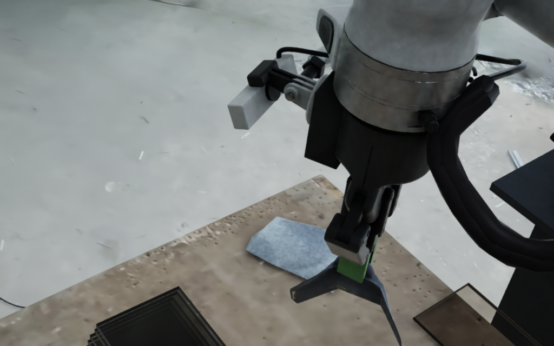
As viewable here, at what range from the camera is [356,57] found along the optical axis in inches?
20.55

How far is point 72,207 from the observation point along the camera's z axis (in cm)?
203.7

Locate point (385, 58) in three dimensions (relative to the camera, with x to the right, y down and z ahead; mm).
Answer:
(66, -70, 506)

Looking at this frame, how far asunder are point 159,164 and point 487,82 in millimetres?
1713

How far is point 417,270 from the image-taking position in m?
0.932

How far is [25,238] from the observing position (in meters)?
1.943

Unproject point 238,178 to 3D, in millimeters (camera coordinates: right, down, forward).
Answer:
(-102, 14, 2185)

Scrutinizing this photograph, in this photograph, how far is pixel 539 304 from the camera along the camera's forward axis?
1112 millimetres

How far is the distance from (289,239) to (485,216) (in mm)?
408

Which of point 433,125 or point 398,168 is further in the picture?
point 398,168

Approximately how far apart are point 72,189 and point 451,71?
1.694m

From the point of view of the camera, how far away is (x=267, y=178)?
2.198m

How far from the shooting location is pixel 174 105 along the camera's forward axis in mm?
2386

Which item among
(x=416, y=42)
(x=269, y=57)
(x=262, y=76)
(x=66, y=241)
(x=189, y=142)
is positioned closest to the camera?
(x=416, y=42)

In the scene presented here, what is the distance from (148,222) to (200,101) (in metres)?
0.518

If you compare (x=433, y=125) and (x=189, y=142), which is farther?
(x=189, y=142)

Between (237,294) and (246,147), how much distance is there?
1422 millimetres

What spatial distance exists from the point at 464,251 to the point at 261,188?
0.542 m

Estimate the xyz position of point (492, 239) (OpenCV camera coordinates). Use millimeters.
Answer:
(141, 43, 542)

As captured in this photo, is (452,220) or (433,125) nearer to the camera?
(433,125)

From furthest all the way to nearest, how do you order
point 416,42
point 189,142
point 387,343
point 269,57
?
point 269,57
point 189,142
point 387,343
point 416,42

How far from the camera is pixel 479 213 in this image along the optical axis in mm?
545

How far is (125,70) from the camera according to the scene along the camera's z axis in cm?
249.0
